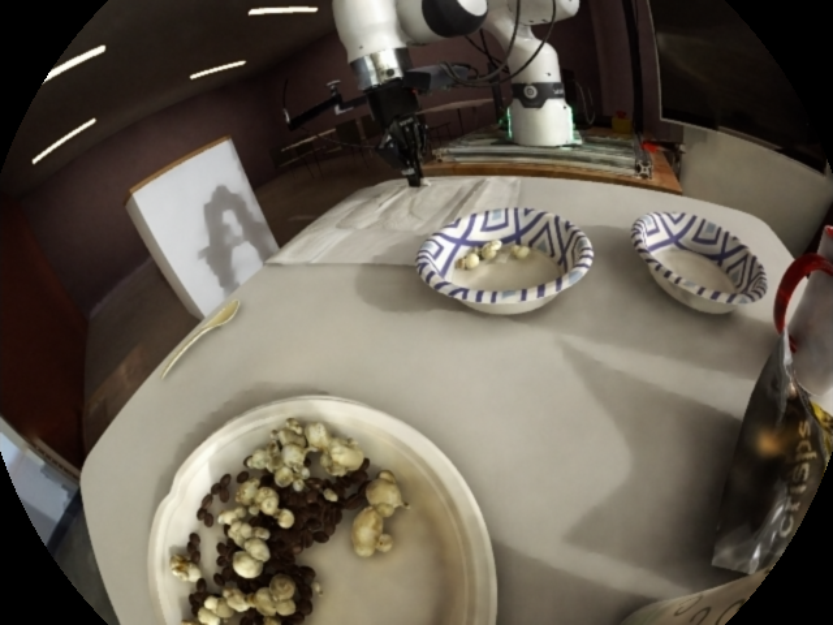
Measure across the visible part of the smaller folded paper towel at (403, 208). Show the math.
Actual size ≈ 19.9 cm
Edges: (336, 227), (459, 193)
Apparent size = √((459 - 336)² + (227 - 193)²) = 128 px
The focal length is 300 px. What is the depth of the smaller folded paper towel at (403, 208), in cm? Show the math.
Depth = focal length × actual size / apparent size = 300 × 19.9 / 128 = 46.6 cm
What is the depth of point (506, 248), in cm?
29.4
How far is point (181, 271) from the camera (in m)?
1.497
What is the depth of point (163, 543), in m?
0.107
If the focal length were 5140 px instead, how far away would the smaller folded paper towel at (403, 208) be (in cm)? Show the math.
Depth = focal length × actual size / apparent size = 5140 × 19.9 / 128 = 799.1 cm
